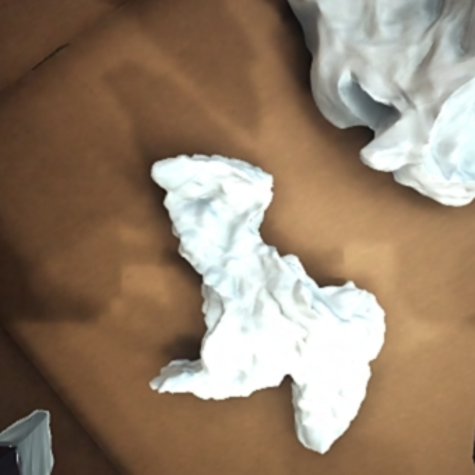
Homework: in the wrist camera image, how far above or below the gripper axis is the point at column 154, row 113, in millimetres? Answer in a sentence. You need 60 mm up.
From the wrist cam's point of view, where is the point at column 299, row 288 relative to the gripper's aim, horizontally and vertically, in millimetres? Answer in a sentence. Shift 10 mm to the right and 17 mm up.
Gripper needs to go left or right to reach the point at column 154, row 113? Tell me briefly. Left, no doubt.
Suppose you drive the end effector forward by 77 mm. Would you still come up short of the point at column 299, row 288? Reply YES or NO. NO.
